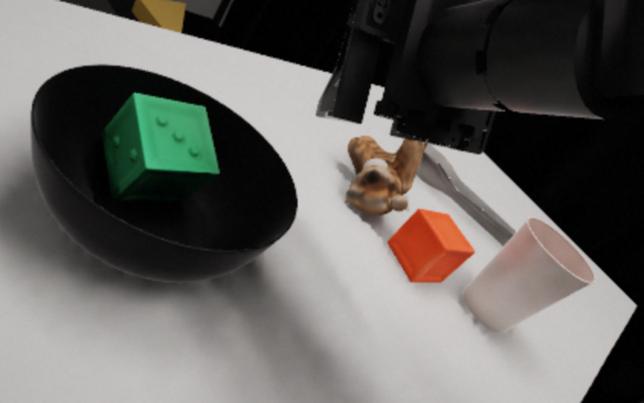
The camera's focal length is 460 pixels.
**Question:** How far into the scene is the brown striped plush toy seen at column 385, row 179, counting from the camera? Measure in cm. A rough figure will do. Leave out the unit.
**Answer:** 50

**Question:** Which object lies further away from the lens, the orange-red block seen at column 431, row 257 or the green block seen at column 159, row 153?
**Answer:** orange-red block

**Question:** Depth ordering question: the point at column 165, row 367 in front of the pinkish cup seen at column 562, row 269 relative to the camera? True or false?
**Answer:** true

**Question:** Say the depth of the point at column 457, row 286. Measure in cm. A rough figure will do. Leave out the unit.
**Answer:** 52

